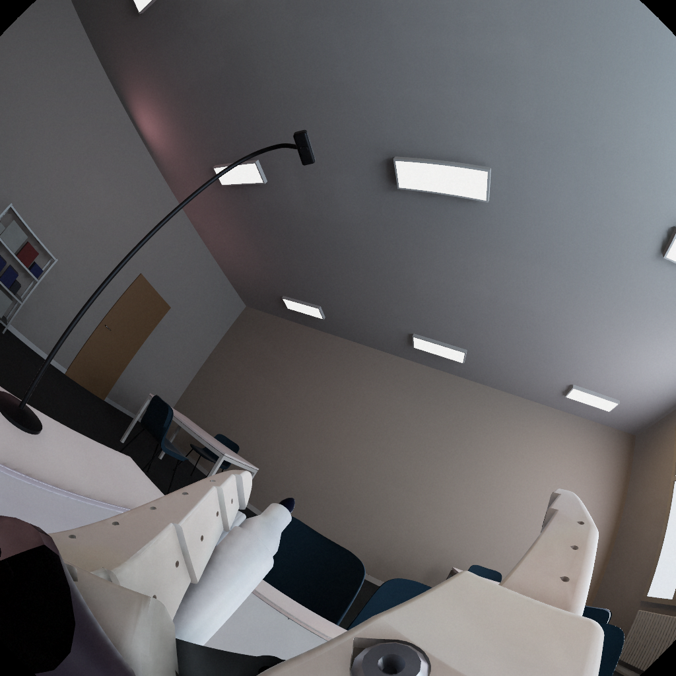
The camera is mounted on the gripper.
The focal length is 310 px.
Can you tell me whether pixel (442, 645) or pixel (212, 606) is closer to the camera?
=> pixel (442, 645)
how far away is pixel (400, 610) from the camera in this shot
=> ~18 mm
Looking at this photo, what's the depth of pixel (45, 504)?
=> ~223 mm
